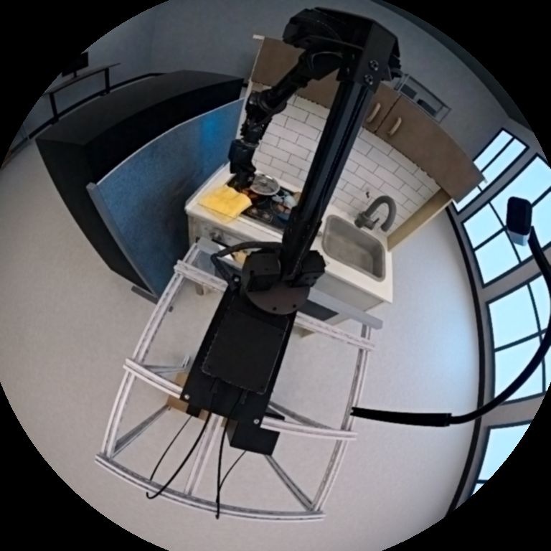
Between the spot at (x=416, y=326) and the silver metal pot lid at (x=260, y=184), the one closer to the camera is the silver metal pot lid at (x=260, y=184).
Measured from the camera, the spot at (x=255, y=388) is 235 mm away.
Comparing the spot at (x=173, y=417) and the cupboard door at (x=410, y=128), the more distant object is the spot at (x=173, y=417).
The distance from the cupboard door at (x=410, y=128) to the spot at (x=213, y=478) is 1530 mm.
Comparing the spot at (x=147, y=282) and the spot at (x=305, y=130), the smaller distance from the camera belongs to the spot at (x=305, y=130).
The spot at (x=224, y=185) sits 537 mm from the camera.
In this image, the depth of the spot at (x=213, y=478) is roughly 638 mm.
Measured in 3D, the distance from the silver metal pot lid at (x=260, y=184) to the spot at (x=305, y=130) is 207 mm.
